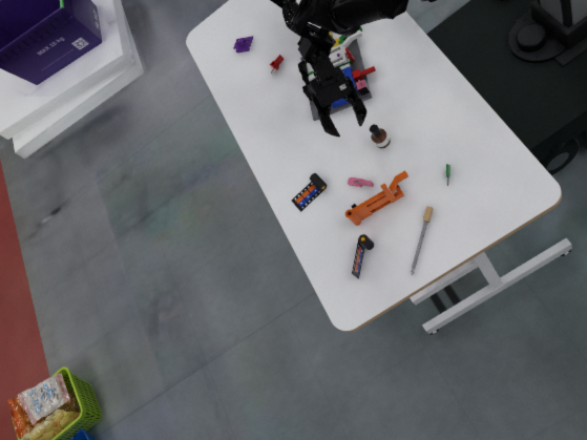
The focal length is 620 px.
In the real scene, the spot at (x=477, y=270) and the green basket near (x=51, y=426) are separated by 1.8 m, point to point.
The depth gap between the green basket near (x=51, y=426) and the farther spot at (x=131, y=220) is 0.5 m.
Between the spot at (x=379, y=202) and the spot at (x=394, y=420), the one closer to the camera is the spot at (x=379, y=202).
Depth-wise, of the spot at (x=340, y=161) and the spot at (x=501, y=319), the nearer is the spot at (x=340, y=161).
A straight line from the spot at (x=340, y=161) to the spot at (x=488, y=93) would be 0.7 m long.
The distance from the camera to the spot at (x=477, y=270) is 2.2 m.
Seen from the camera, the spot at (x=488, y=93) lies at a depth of 2.1 m.
